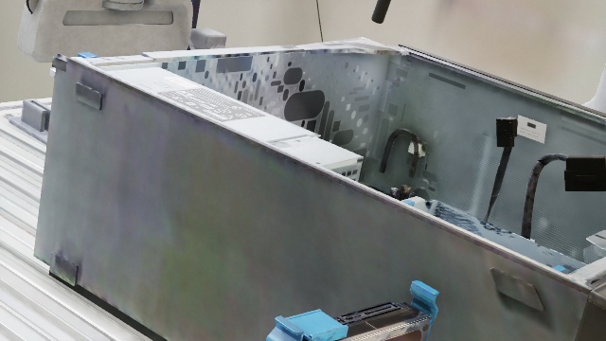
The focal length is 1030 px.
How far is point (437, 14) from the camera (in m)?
2.38
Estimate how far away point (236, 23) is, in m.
2.76
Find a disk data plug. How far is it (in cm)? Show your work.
Location: (506, 134)
Opposite edges: (506, 118), (506, 147)
Size in the image = 147 − 118 = 29 px
Physical size ≈ 2.0 cm
Depth = focal length × physical size ÷ size in the image = 1030 × 2.0 ÷ 29 = 71.0 cm
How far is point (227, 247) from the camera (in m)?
0.69
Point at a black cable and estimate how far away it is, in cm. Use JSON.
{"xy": [503, 163], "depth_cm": 73.0}
